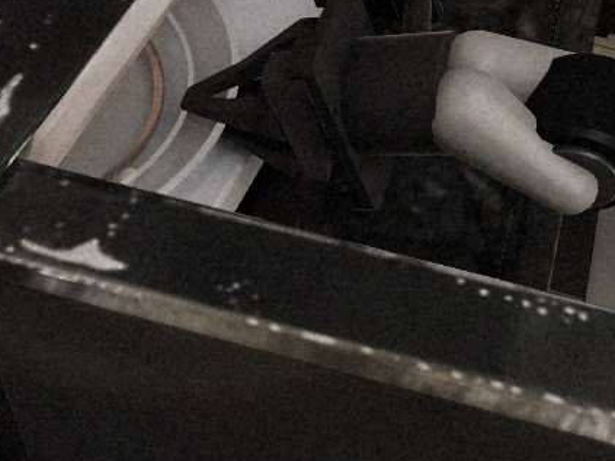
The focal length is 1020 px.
Seen from the camera, point (548, 343) lies at a depth of 25 centimetres.
Seen from the camera, point (544, 358) lies at a depth of 24 centimetres.
Seen from the camera, point (181, 326) lies at a depth of 24 centimetres.
